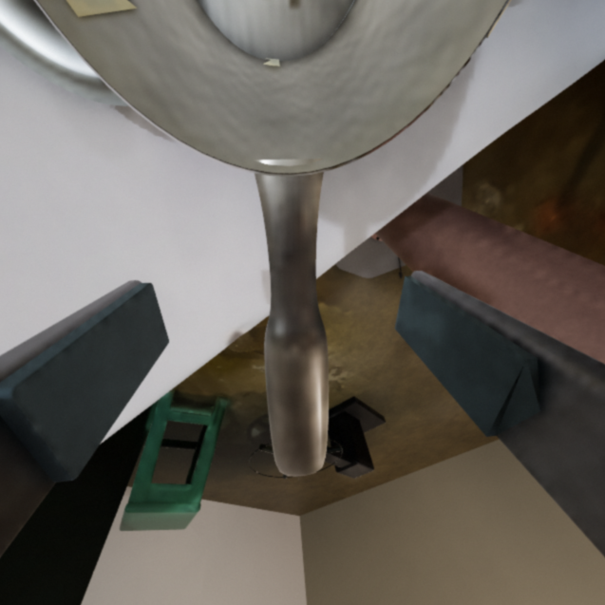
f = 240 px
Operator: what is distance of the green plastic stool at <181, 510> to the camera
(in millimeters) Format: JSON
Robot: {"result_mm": 953}
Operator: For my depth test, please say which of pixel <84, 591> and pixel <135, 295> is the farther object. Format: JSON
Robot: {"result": "pixel <84, 591>"}
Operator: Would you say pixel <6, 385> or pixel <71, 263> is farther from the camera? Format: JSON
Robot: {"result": "pixel <71, 263>"}
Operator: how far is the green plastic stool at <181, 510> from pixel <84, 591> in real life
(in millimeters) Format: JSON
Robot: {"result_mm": 303}
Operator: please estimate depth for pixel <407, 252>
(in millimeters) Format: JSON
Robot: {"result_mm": 570}
